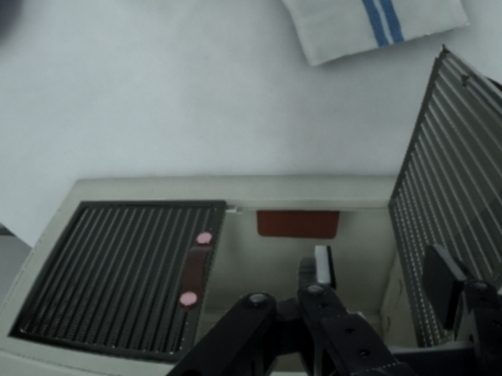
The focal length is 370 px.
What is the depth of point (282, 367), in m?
0.56
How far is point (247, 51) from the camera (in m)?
0.35
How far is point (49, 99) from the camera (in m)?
0.38
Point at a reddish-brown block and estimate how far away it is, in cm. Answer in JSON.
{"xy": [312, 226], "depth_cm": 44.9}
